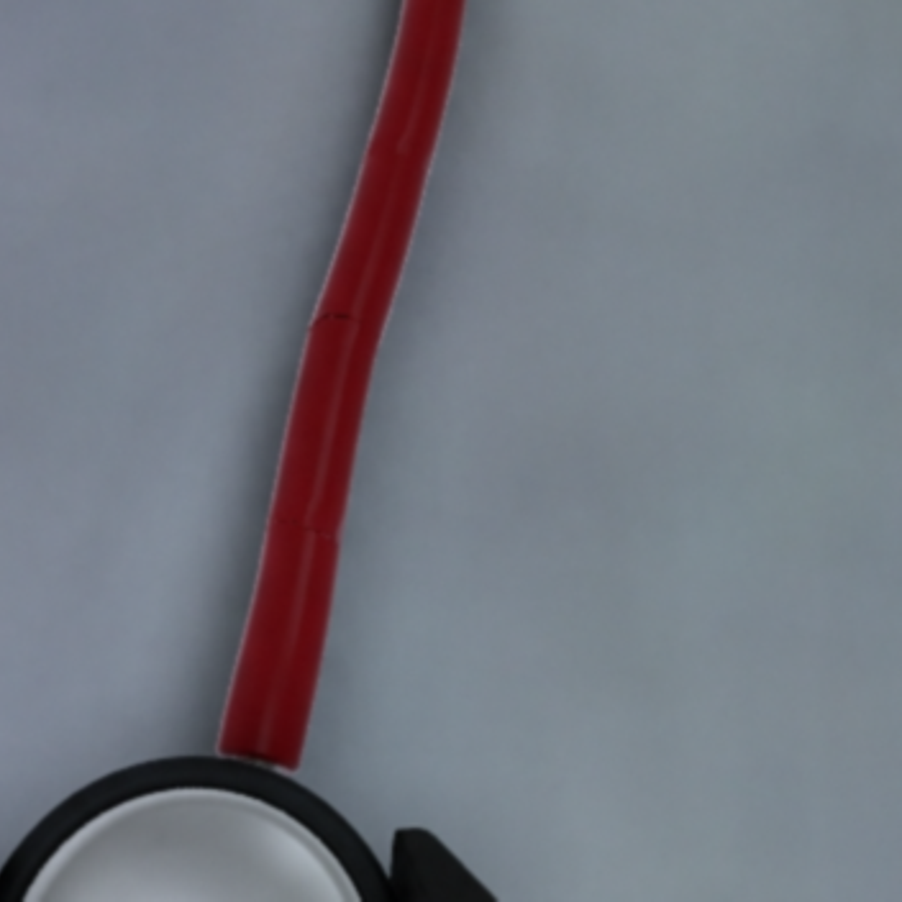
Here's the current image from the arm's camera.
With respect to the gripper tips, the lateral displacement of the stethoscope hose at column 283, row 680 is 0.9 cm to the right.
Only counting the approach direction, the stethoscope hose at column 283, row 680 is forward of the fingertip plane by 1.2 cm.
